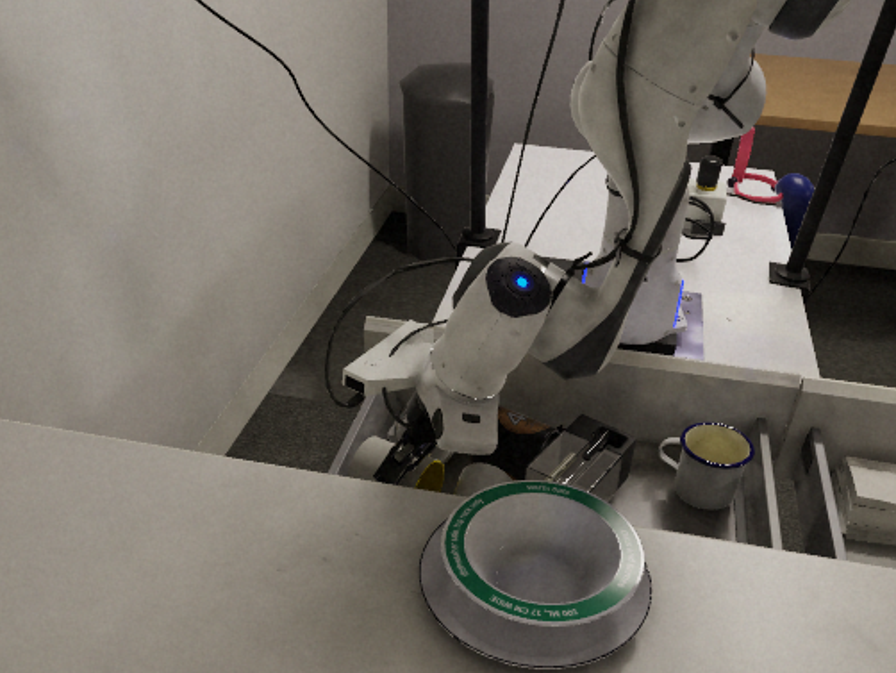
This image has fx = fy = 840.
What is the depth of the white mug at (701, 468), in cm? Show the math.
Physical size ≈ 11.0 cm
Edges: (674, 482), (753, 443)
Apparent size = √((753 − 674)² + (482 − 443)²) = 88 px
Depth = focal length × physical size ÷ apparent size = 840 × 11.0 ÷ 88 = 105.0 cm
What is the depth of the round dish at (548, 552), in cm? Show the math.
Physical size ≈ 16.5 cm
Edges: (443, 553), (643, 553)
Apparent size = 643 − 443 = 200 px
Depth = focal length × physical size ÷ apparent size = 840 × 16.5 ÷ 200 = 69.3 cm
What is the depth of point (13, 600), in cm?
70.2
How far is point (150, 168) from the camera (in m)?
1.704
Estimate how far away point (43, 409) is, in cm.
148.8
